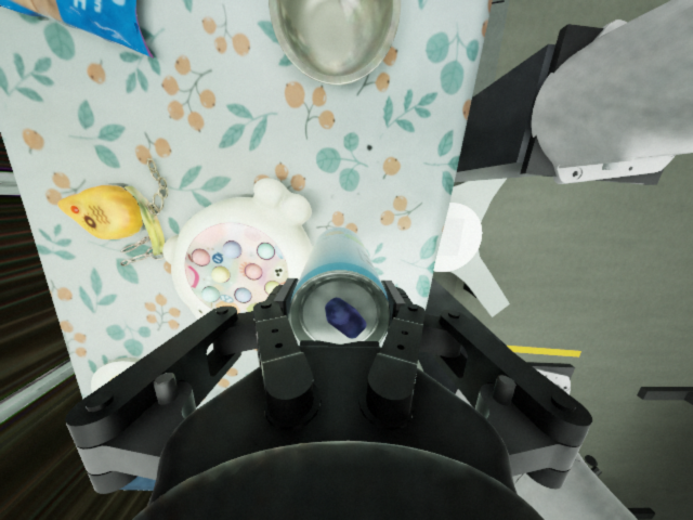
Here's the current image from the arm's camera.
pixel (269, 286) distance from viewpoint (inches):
12.4
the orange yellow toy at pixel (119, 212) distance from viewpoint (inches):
11.8
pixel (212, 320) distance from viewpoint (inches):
3.8
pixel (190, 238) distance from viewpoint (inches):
11.7
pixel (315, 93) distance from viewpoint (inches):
11.6
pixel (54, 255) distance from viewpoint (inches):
13.5
